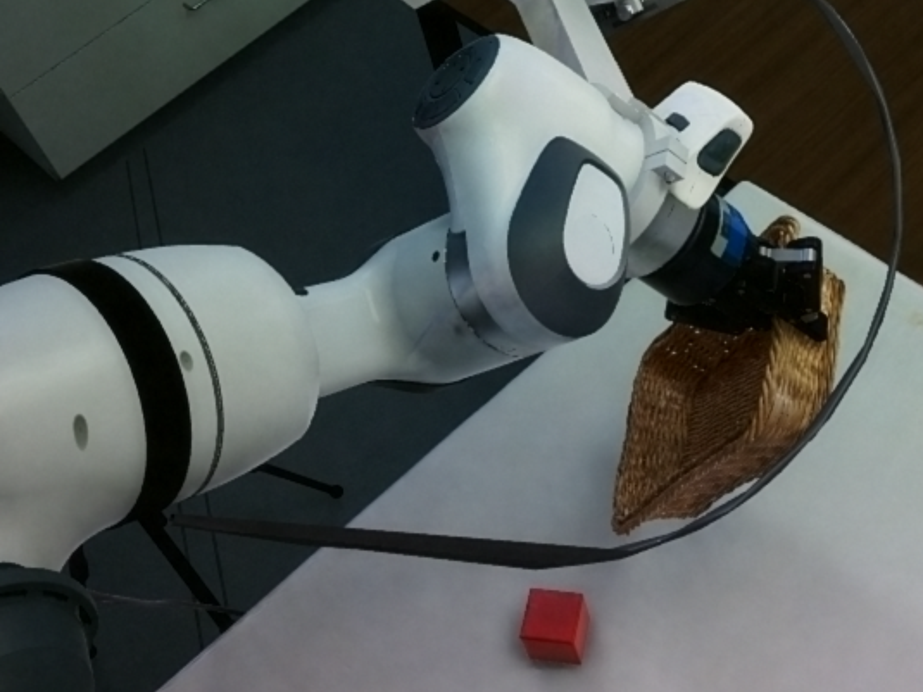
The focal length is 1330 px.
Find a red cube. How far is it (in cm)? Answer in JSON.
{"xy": [546, 613], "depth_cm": 118.3}
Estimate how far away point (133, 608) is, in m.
2.190
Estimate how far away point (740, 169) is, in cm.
154.1
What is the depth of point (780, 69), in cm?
162.0
